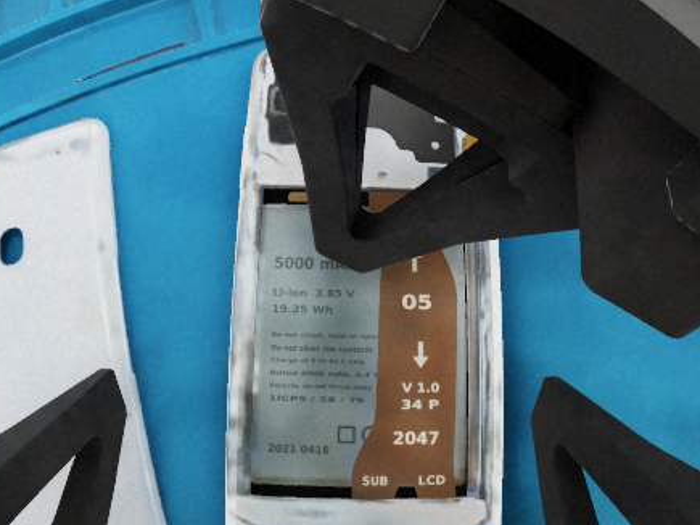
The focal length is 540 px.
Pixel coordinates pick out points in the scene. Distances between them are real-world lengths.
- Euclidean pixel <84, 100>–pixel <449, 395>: 15 centimeters.
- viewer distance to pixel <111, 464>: 10 centimeters.
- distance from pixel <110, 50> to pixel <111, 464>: 15 centimeters.
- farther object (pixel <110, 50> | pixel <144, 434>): Pixel <110, 50>.
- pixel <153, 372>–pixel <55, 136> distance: 9 centimeters.
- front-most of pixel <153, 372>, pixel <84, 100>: Pixel <153, 372>.
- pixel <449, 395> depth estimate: 14 centimeters.
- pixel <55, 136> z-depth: 16 centimeters.
